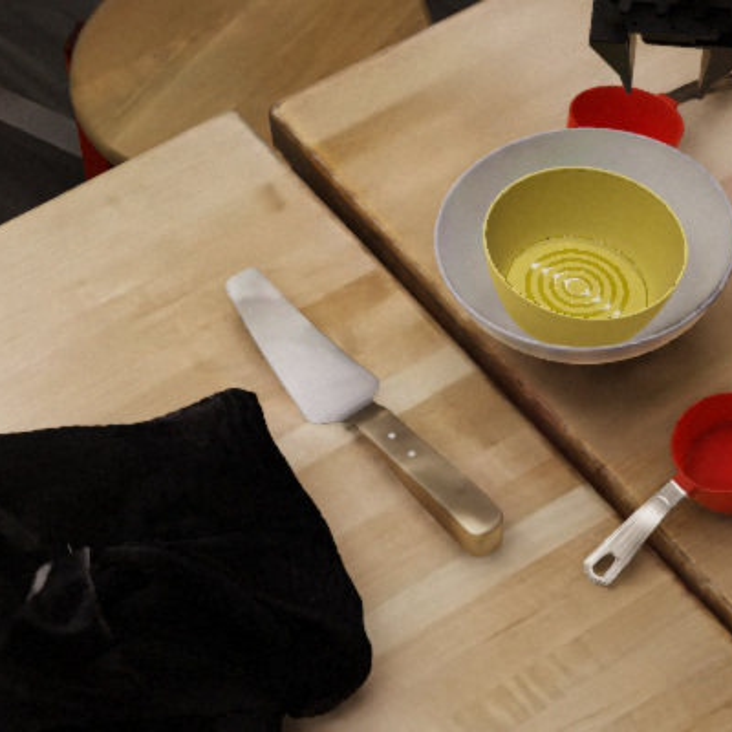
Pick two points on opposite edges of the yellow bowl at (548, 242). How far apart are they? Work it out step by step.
True size ~ 11.7 cm
Edge pixels: (486, 257), (687, 257)
Size in pixels = 687 - 486 = 201 px
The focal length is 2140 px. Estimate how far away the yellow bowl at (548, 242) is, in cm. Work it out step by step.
Depth = focal length * true size / size in pixels = 2140 * 11.7 / 201 = 124.6 cm
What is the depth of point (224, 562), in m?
1.119
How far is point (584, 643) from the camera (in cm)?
115.3
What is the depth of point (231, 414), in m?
1.204
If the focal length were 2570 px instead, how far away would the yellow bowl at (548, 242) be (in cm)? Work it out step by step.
Depth = focal length * true size / size in pixels = 2570 * 11.7 / 201 = 149.6 cm
